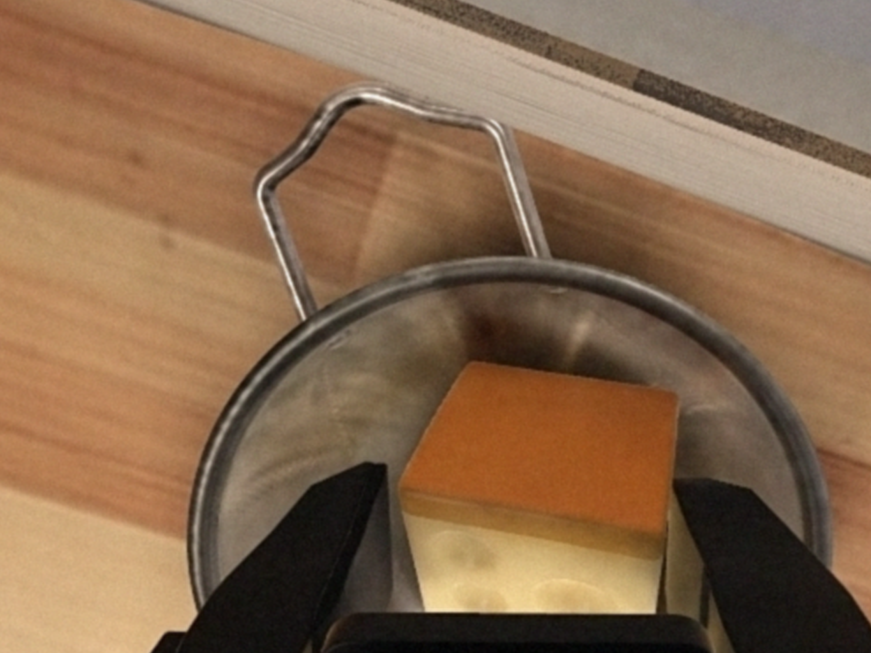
For alignment with point x=360, y=415, the direction of travel is left.
For the fingertips to be even with point x=360, y=415, the arm must advance 0.7 inches.
Horizontally, point x=454, y=369 is offset from the gripper to the left.
Lining the jaws up with point x=550, y=394 requires a translation of 0.1 inches to the right and 0.8 inches up.
Along where the gripper points, the separation between its tips and point x=454, y=369 is 0.8 inches.
